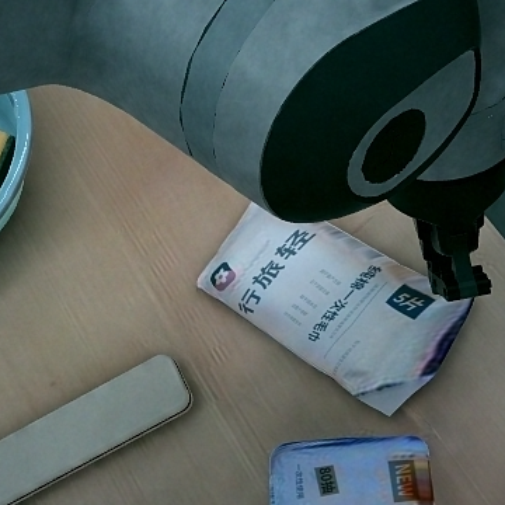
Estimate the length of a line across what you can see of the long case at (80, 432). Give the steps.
Physical size ≈ 4.6 cm
Endpoints: (66, 405), (95, 459)
Size in pixels = √((95 − 66)² + (459 − 405)²) = 61 px
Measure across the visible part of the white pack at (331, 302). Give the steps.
Physical size ≈ 18.4 cm
Endpoints: (223, 243), (441, 362)
Size in pixels = √((441 − 223)² + (362 − 243)²) = 248 px
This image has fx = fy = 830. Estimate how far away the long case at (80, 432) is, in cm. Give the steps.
Depth = focal length × physical size / size in pixels = 830 × 4.6 / 61 = 62.6 cm
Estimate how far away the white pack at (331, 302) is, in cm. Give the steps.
Depth = focal length × physical size / size in pixels = 830 × 18.4 / 248 = 61.6 cm
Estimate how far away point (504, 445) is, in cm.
56.0
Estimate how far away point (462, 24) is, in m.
0.303
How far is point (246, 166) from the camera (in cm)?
30.7
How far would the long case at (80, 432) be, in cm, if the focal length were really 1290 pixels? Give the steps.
Depth = focal length × physical size / size in pixels = 1290 × 4.6 / 61 = 97.3 cm
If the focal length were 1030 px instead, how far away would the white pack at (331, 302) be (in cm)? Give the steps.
Depth = focal length × physical size / size in pixels = 1030 × 18.4 / 248 = 76.4 cm
